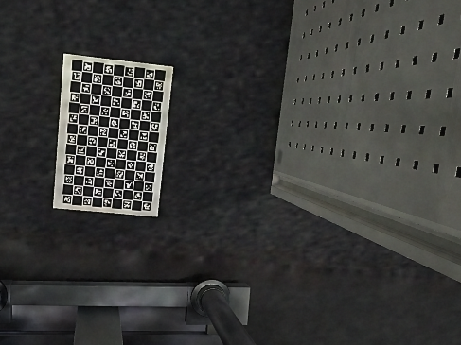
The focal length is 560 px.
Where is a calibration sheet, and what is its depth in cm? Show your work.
Position in the image: (110, 125)
Endpoints: (105, 212), (118, 60)
Span in the image = √((118 - 105)² + (212 - 60)²) = 153 px
Actual span ≈ 29.6 cm
Distance from the camera = focal length · actual span / span in the image = 560 · 29.6 / 153 = 108.3 cm
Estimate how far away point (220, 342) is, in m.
1.145
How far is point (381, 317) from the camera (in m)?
1.253
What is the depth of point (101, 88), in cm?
108.3
